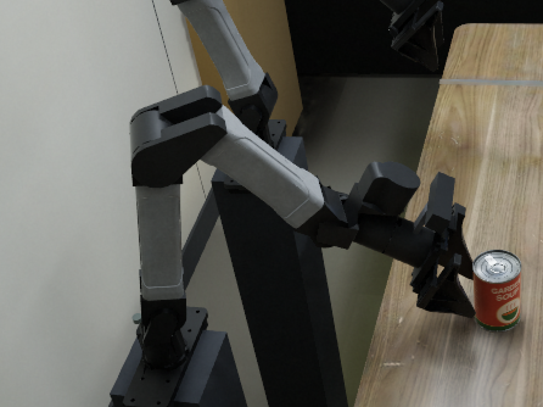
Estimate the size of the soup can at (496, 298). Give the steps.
True size ≈ 11.9 cm
Opposite edges: (496, 250), (496, 332)
Size in pixels = 332 - 250 = 82 px
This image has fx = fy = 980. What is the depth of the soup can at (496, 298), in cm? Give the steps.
Depth = focal length * true size / size in pixels = 980 * 11.9 / 82 = 142.2 cm
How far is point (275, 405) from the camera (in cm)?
220.1
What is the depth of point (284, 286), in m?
1.923
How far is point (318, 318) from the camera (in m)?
2.032
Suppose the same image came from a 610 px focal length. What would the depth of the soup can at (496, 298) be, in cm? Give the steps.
Depth = focal length * true size / size in pixels = 610 * 11.9 / 82 = 88.5 cm
